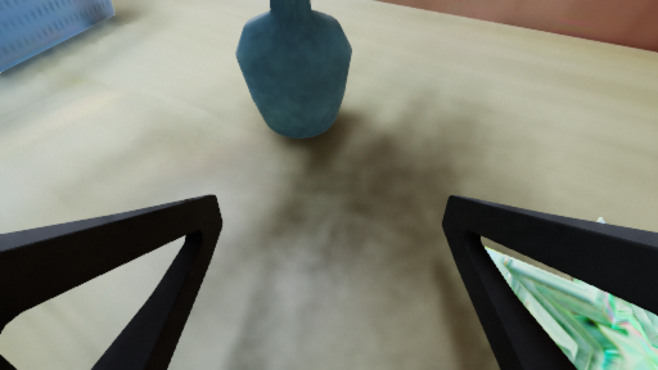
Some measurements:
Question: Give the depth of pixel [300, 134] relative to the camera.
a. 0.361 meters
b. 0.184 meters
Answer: b

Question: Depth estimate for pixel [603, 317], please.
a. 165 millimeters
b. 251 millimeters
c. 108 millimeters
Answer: c

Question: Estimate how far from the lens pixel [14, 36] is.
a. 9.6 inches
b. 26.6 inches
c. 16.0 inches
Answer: a

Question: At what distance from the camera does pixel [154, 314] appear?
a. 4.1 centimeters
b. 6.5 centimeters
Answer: b

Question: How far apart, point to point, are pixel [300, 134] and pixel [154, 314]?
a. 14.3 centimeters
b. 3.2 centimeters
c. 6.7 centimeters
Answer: a

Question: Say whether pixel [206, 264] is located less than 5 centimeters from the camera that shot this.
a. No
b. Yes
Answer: a

